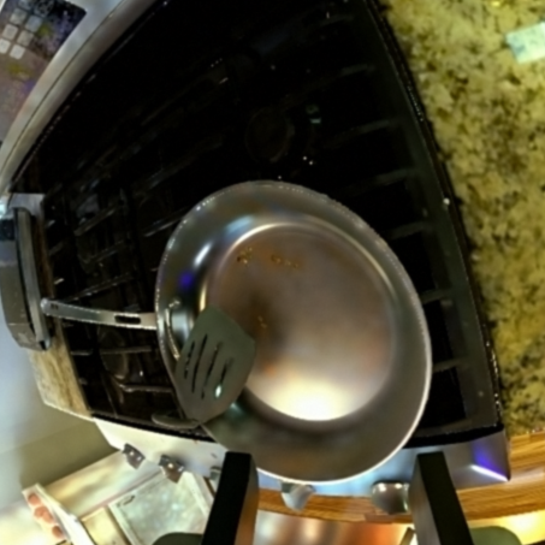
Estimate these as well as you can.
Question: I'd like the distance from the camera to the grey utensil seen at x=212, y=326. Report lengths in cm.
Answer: 33.1 centimeters

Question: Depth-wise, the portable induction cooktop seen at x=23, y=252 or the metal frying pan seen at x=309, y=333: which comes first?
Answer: the metal frying pan

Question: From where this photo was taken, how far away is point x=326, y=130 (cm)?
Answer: 33.0 centimeters

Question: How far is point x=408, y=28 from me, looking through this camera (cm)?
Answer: 24.7 centimeters

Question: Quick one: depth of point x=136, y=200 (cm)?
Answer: 50.1 centimeters

